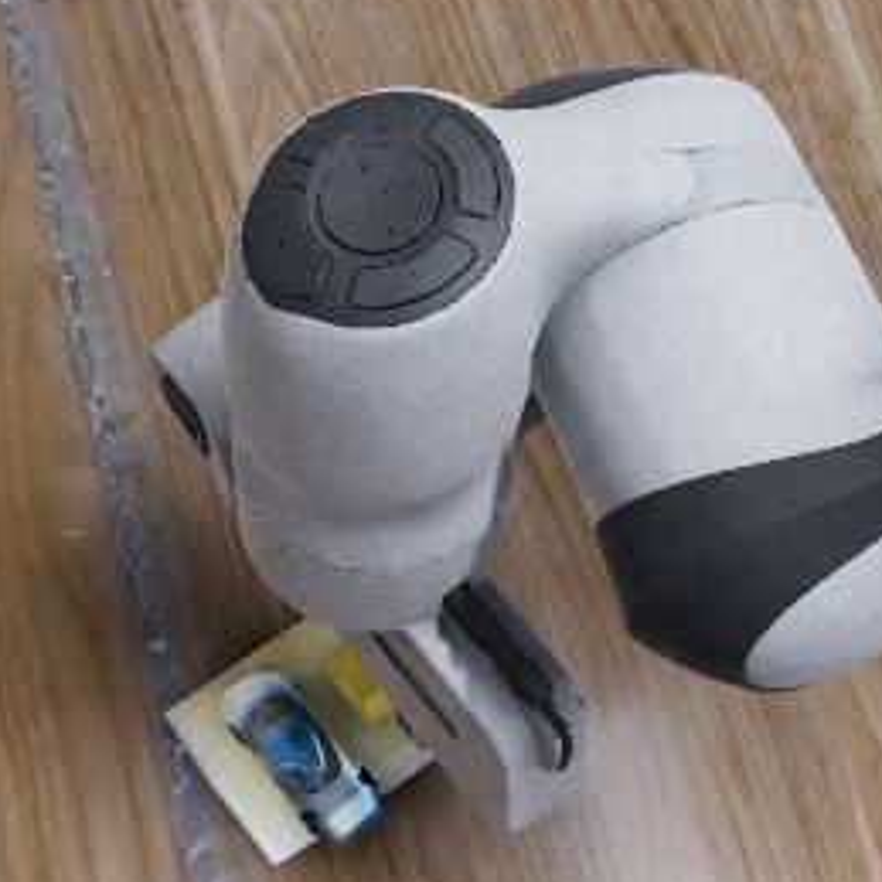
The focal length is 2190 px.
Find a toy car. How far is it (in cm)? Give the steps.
Position in the image: (308, 761)
Edge pixels: (242, 677), (363, 833)
Apparent span = √((363 - 242)² + (833 - 677)²) = 197 px
True span ≈ 7.7 cm
Depth = focal length · true span / apparent span = 2190 · 7.7 / 197 = 85.6 cm
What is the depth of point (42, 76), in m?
0.997
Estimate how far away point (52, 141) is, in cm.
98.3
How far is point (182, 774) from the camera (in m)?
0.865
